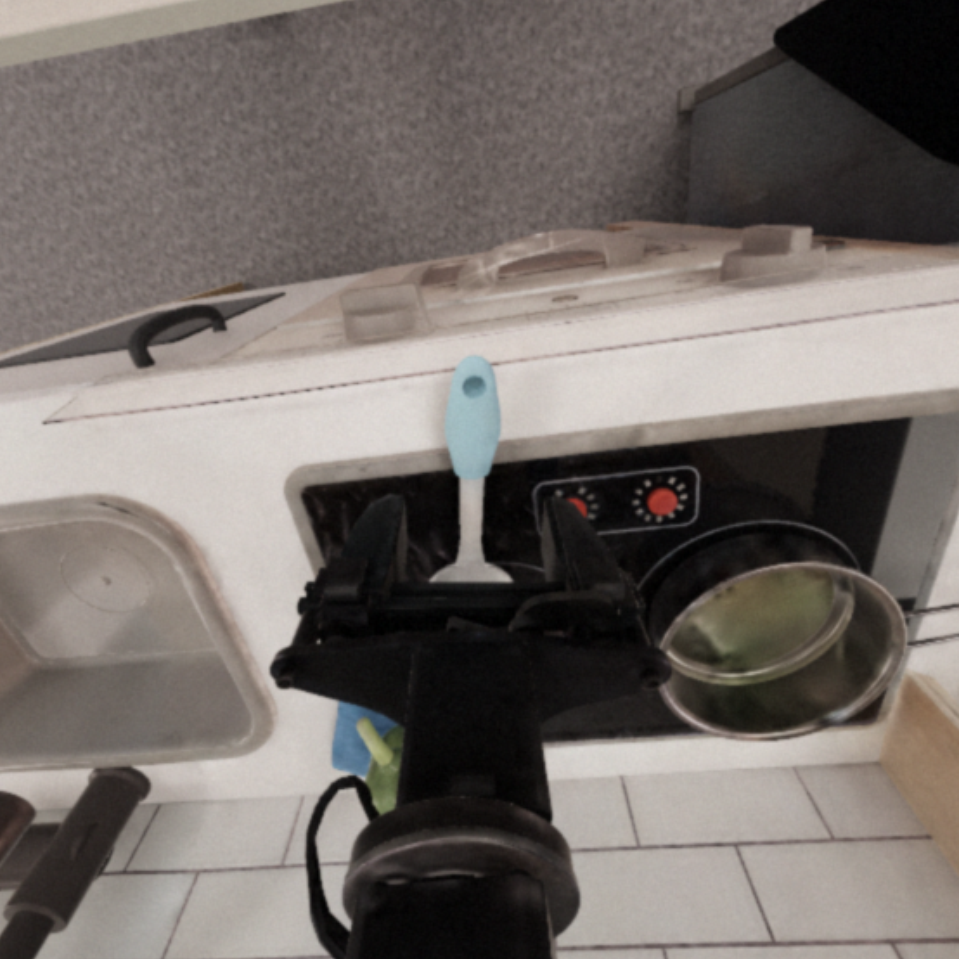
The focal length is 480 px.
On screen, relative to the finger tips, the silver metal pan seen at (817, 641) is lower.
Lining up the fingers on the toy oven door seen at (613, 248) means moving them 91 mm right and 83 mm up.
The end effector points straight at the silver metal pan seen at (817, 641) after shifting 166 mm right and 80 mm down.
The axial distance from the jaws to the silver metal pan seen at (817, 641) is 12 mm.
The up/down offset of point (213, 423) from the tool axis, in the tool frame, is 27 mm up.
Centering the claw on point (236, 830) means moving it 143 mm left and 238 mm down.
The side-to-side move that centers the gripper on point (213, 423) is 105 mm left.
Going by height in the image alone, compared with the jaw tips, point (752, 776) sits lower.
